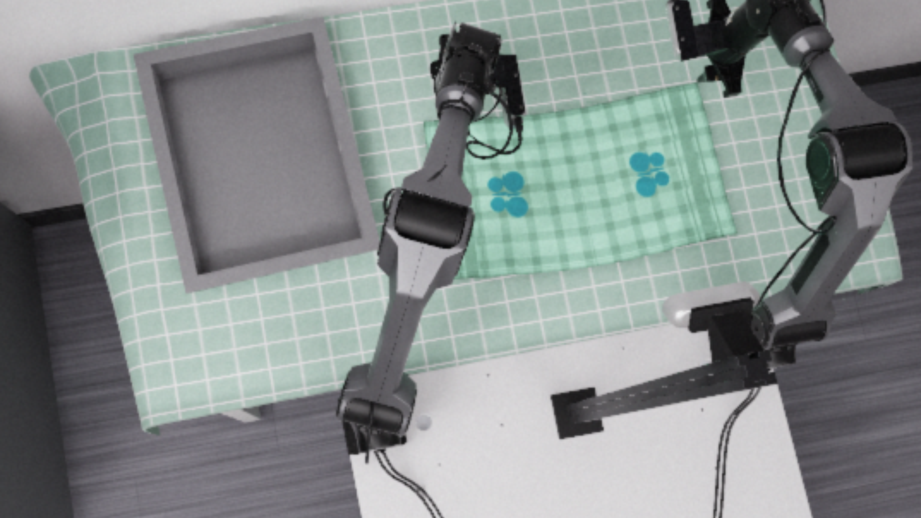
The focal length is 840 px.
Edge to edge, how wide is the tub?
0.29 m
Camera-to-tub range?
1.31 m
